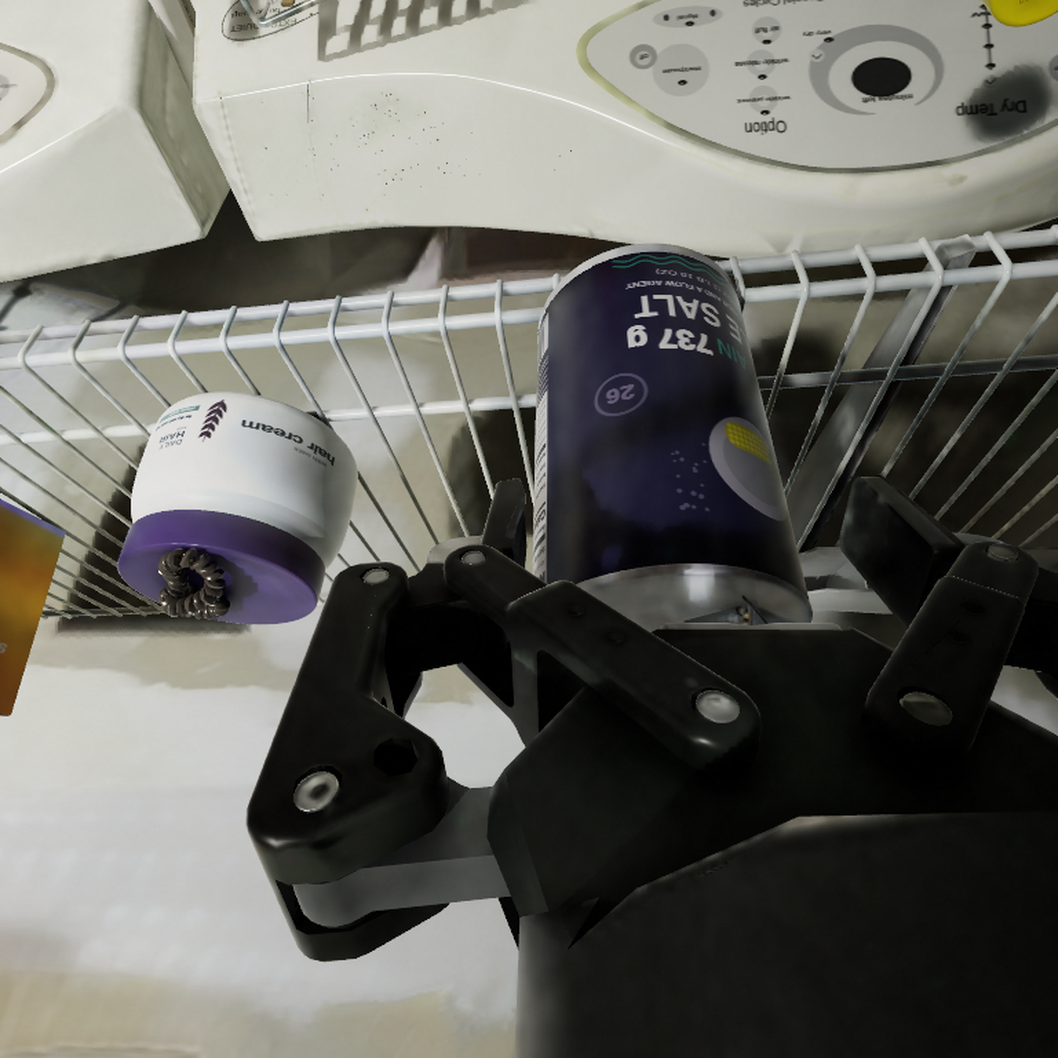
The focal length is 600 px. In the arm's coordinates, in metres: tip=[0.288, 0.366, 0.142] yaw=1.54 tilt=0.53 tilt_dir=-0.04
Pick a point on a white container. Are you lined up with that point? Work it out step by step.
White container: pixel (272, 451)
Going straight down, the gripper lands at: (648, 256)
Offset right in the image ≈ -0.166 m
Offset up in the image ≈ -0.072 m
Image right, in the arm's axes = (cos(yaw), sin(yaw)) = (cos(1.54), sin(1.54)) = (0.031, 1.000)
Image up, in the arm's axes = (-sin(yaw), cos(yaw)) = (-1.000, 0.031)
Move = offset right × image right + offset up × image up = -0.166 × (0.031, 1.000) + (-0.072) × (-1.000, 0.031) = (0.067, -0.168) m
New position = tip + move = (0.288, 0.366) + (0.067, -0.168) = (0.355, 0.198) m
Length of the move = √(0.067² + (-0.168)²) = 0.181 m
Lined up (within 0.02 m)? 0.181 ≥ 0.02, so no
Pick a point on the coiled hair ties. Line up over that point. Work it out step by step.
Coiled hair ties: pixel (179, 590)
Going straight down, the gripper lands at: (648, 256)
Offset right in the image ≈ -0.204 m
Offset up in the image ≈ -0.097 m
Image right, in the arm's axes = (cos(yaw), sin(yaw)) = (cos(1.54), sin(1.54)) = (0.031, 1.000)
Image up, in the arm's axes = (-sin(yaw), cos(yaw)) = (-1.000, 0.031)
Move = offset right × image right + offset up × image up = -0.204 × (0.031, 1.000) + (-0.097) × (-1.000, 0.031) = (0.091, -0.207) m
New position = tip + move = (0.288, 0.366) + (0.091, -0.207) = (0.379, 0.159) m
Length of the move = √(0.091² + (-0.207)²) = 0.226 m
Already lined up (within 0.02 m)? 0.226 ≥ 0.02, so no
